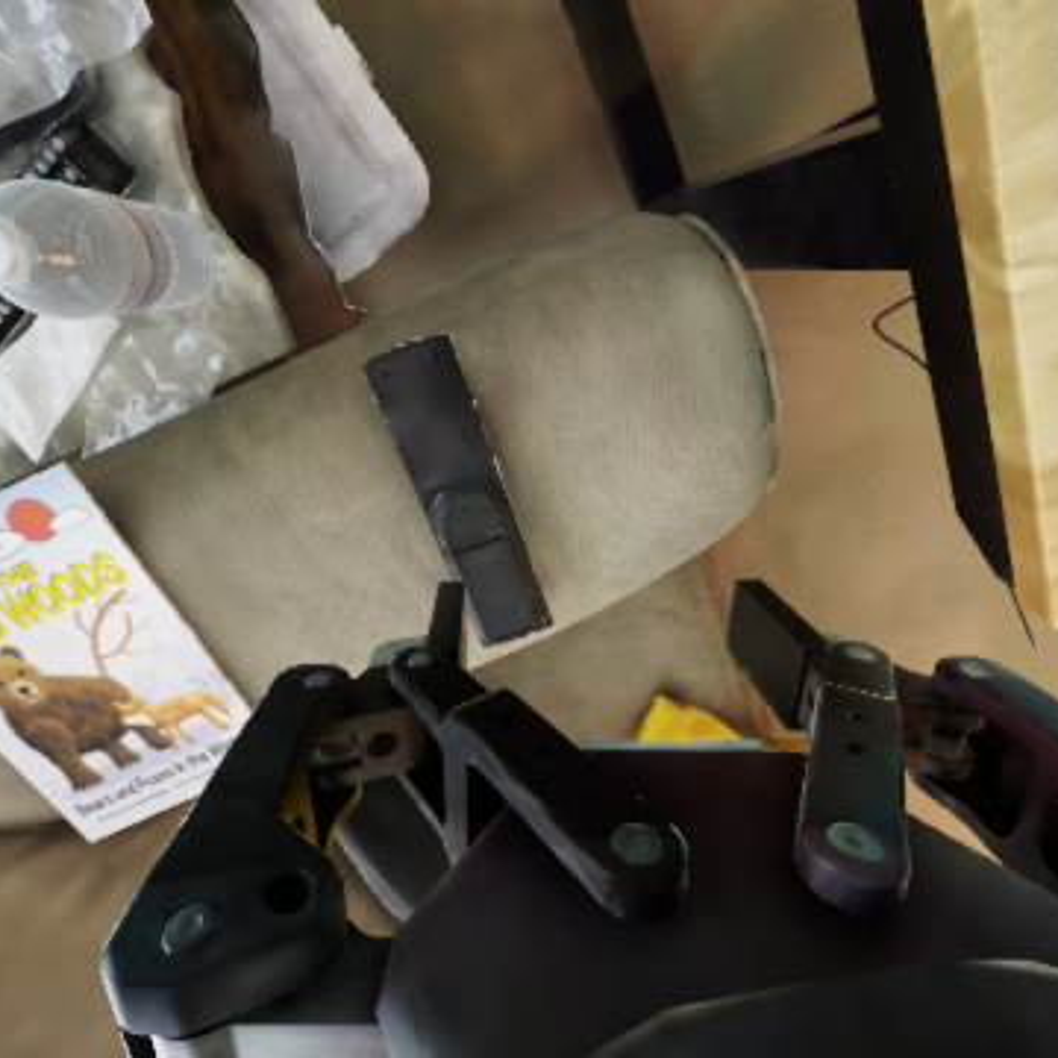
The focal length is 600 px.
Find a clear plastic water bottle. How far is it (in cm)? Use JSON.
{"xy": [92, 245], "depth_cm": 27.8}
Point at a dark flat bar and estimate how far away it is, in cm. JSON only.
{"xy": [448, 459], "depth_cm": 33.6}
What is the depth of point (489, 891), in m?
0.07
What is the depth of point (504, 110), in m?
0.90
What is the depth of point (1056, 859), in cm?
9.7
